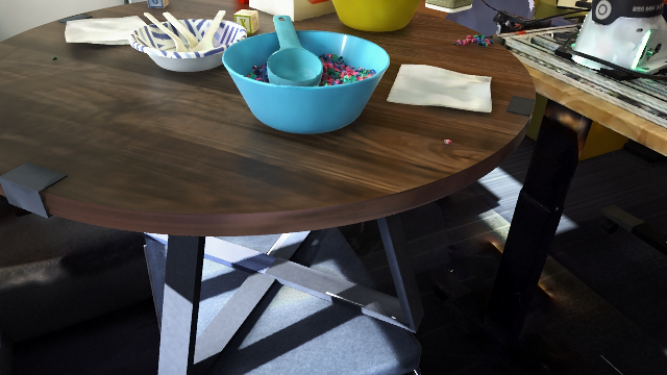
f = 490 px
Compare the depth of the spot at (x=220, y=266) and the blue bowl at (x=306, y=102); which is closer to the camera? -> the blue bowl at (x=306, y=102)
If I'm looking through this camera, how far away is the white napkin at (x=412, y=79)? Measure in cm. Spell it out. -> sixty-four centimetres
Compute the depth of the spot at (x=450, y=101) in camera coordinates. Measure in cm. Spell it out. -> fifty-seven centimetres
What depth does the camera see the blue scoop at (x=300, y=71) at? Measure in cm. Spell it out. -> fifty-five centimetres
Which would the camera see as farther away: the spot at (x=627, y=277) or the spot at (x=661, y=368)? -> the spot at (x=627, y=277)
Let me know whether the spot at (x=46, y=89) is farther from the camera than 90 centimetres. Answer yes or no. -> no
What's the distance from my viewpoint to the spot at (x=237, y=373)? Measure in cm. Spell it out. -> seventy-six centimetres
